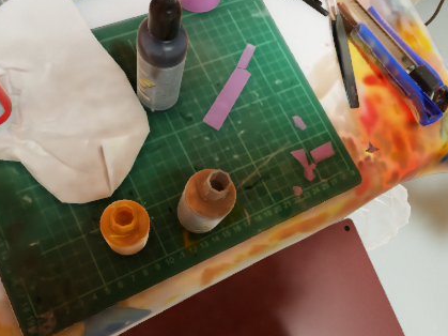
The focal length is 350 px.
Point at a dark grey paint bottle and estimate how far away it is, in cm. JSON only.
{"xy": [157, 59], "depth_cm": 22.1}
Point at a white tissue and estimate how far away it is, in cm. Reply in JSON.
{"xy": [79, 91], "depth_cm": 26.6}
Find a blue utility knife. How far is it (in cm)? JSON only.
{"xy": [370, 37], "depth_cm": 32.3}
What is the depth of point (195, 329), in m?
0.638
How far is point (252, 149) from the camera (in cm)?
29.4
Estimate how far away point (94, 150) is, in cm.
25.3
